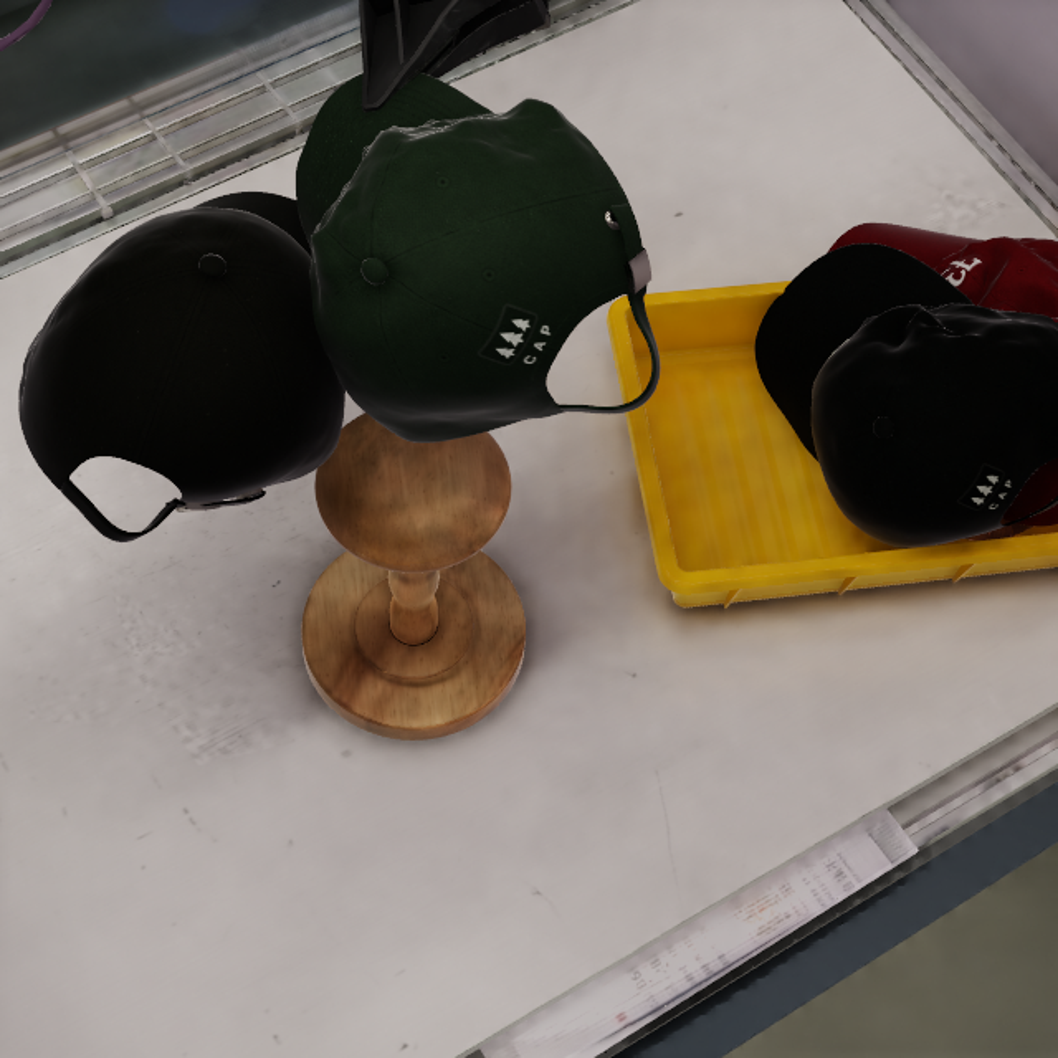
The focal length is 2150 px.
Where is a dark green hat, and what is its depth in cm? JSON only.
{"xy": [453, 185], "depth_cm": 110.9}
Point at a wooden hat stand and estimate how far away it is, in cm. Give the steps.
Position in the image: (395, 615)
Edge pixels: (324, 571), (515, 589)
Size in pixels = sqrt((515 - 324)^2 + (589 - 571)^2) = 192 px
Physical size ≈ 13.5 cm
Distance from the camera = focal length * physical size / size in pixels = 2150 * 13.5 / 192 = 151.2 cm
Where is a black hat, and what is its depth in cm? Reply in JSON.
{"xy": [862, 377], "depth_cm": 145.5}
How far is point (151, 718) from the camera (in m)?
1.474
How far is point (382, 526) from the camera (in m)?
1.301
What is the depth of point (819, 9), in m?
1.834
